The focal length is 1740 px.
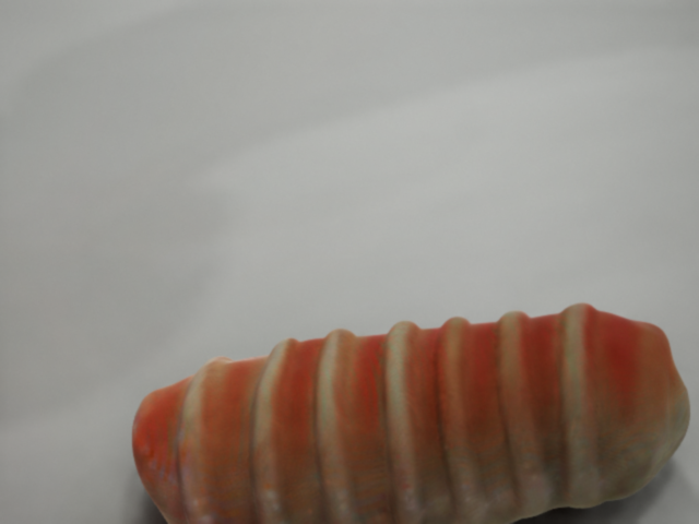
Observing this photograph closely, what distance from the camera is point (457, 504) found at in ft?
1.467

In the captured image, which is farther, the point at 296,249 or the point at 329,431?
the point at 296,249

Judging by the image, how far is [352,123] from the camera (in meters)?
0.646

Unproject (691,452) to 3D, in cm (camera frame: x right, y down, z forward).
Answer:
(9.3, 5.2, 47.2)

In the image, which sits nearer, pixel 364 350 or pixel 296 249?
pixel 364 350

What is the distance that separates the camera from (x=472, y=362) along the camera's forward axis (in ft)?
1.499

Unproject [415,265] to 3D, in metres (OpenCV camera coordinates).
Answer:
(0.021, 0.001, 0.566)

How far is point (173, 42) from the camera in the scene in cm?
72.6

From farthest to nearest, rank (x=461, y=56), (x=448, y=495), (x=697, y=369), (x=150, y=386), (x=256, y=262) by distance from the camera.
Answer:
(x=461, y=56)
(x=256, y=262)
(x=150, y=386)
(x=697, y=369)
(x=448, y=495)

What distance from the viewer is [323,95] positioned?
2.188ft

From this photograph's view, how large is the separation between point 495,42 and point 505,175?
0.095 m

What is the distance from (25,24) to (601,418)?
0.412 meters

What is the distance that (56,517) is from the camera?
49.8 cm

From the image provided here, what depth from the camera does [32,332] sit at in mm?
575

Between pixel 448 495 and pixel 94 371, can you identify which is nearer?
pixel 448 495

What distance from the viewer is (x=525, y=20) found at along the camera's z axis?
68.6 centimetres

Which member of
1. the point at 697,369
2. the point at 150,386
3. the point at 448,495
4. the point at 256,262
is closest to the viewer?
the point at 448,495

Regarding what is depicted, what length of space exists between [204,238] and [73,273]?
0.153 feet

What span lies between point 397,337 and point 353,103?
0.682 ft

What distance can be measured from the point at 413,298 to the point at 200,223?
3.79 inches

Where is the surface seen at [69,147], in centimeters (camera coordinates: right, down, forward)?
(-10.8, -4.4, 67.0)

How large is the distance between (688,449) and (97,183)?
264 millimetres

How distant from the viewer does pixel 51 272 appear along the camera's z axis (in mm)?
602
